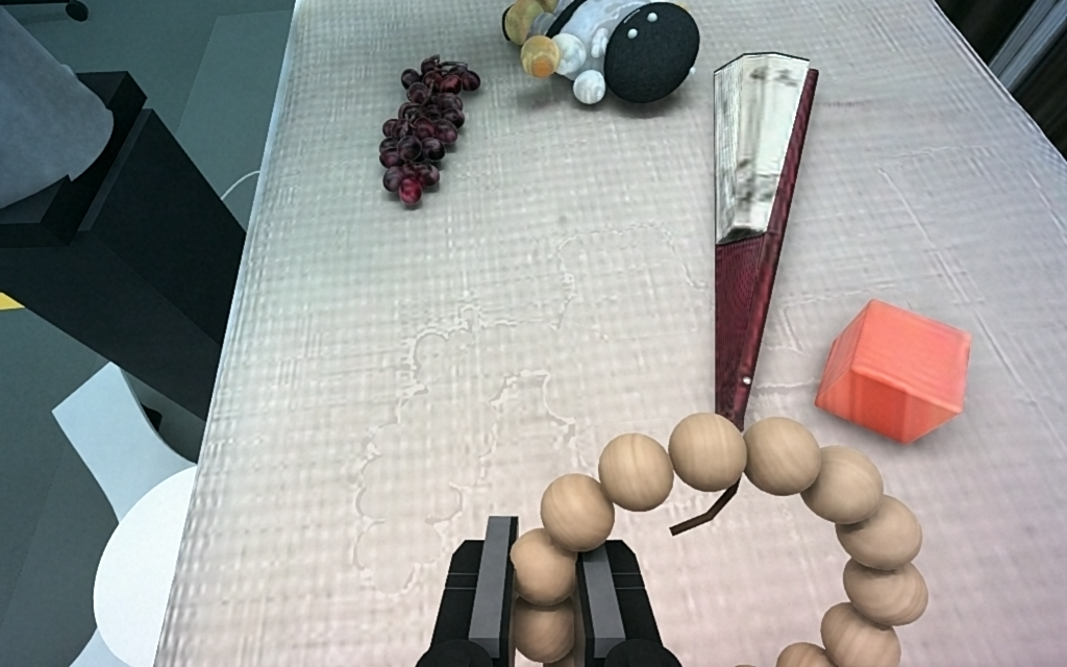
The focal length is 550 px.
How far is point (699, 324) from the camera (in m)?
0.35
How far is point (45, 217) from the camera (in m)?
0.39
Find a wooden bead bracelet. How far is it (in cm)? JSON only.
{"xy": [547, 557], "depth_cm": 10.5}
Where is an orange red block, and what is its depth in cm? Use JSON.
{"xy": [920, 376], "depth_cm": 27.5}
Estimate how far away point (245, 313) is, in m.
0.37
